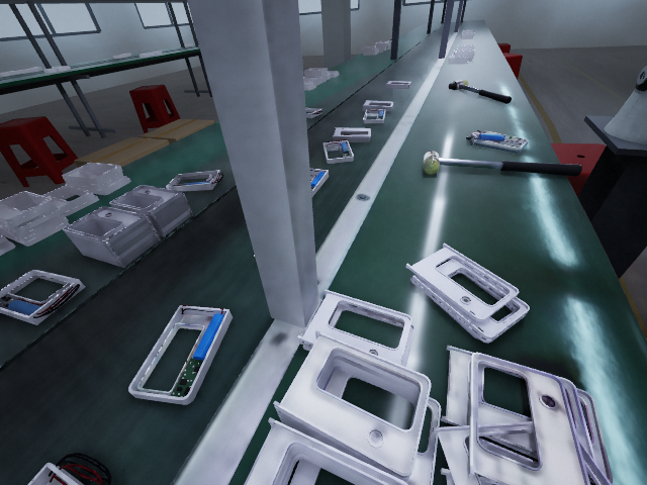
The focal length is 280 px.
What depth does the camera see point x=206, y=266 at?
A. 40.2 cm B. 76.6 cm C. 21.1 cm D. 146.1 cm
A

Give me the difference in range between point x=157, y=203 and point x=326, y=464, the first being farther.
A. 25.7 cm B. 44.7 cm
A

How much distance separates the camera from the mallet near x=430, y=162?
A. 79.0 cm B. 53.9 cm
B

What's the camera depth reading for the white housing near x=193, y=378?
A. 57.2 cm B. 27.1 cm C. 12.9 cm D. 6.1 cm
B

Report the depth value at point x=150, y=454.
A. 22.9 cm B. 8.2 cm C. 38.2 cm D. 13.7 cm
A

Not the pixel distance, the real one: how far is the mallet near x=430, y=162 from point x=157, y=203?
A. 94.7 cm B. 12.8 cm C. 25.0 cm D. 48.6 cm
D

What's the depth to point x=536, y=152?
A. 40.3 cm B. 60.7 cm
B

